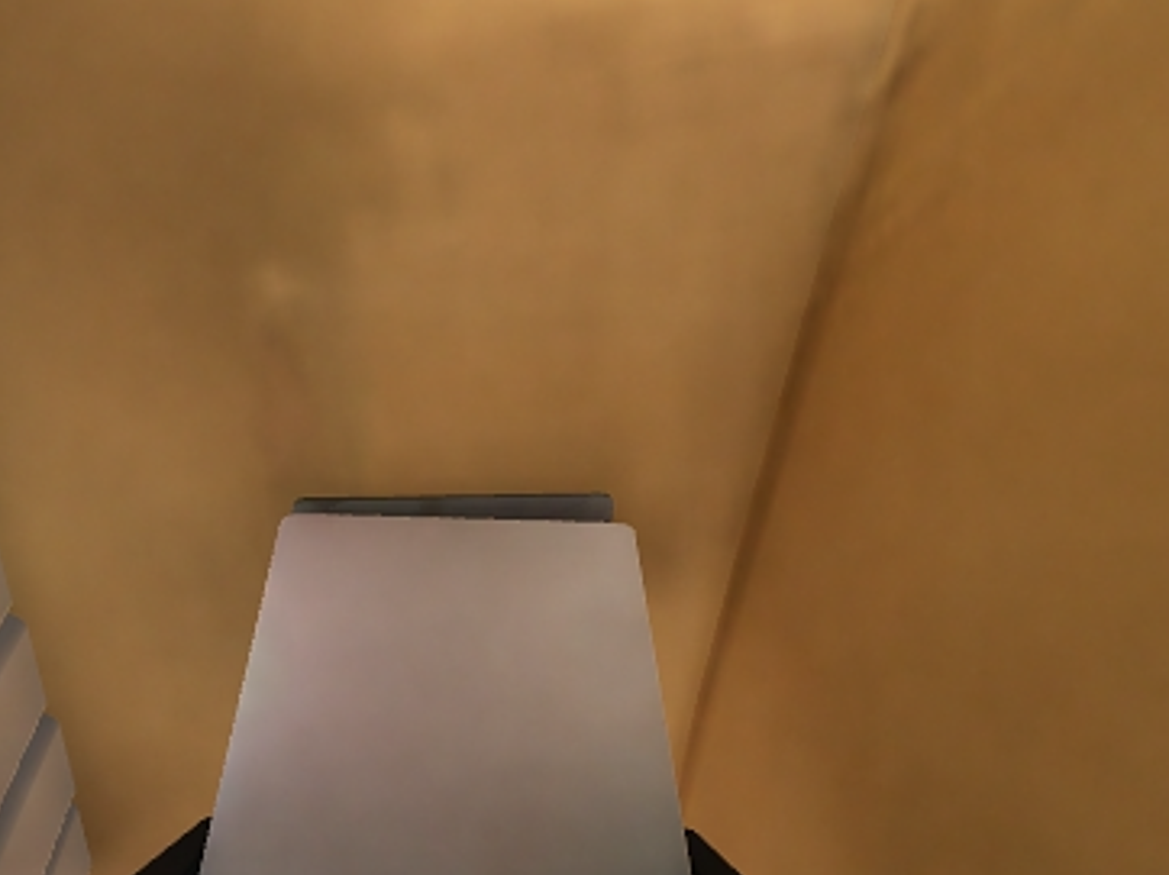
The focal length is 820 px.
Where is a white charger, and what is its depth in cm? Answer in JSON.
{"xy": [379, 721], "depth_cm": 9.8}
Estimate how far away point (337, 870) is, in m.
0.086
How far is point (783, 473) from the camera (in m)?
0.123
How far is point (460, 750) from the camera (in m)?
0.096
